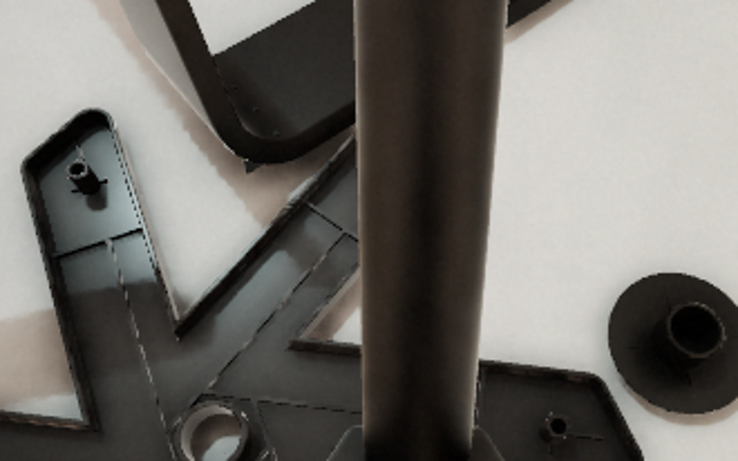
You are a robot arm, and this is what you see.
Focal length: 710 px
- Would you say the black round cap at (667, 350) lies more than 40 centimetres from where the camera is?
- Nope.
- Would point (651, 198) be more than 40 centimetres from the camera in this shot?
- Nope.
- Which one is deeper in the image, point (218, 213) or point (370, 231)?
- Point (218, 213) is the more distant one.
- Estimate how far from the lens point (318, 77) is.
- Around 27.5 centimetres.
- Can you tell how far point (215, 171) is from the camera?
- Its depth is about 27.3 centimetres.
